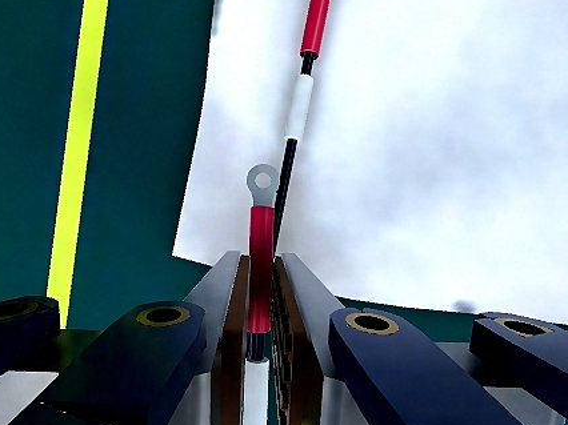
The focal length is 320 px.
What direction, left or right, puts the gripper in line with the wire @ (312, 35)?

Right!

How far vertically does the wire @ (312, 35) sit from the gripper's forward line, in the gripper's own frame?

Estimate: 88mm up.

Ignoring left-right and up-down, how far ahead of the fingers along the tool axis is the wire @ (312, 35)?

39mm more.

